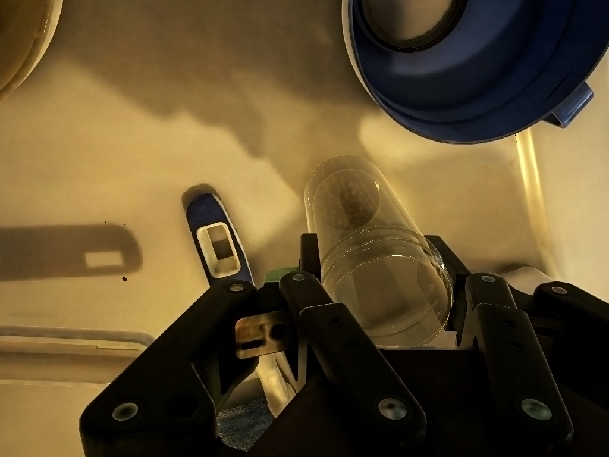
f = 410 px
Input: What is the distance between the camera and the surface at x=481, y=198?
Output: 24.1cm
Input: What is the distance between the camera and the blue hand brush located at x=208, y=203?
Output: 21.8cm
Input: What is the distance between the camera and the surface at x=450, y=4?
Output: 18.9cm
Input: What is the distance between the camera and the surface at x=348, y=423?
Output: 7.5cm
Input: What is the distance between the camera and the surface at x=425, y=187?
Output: 23.6cm
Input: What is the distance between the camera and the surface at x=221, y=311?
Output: 10.6cm
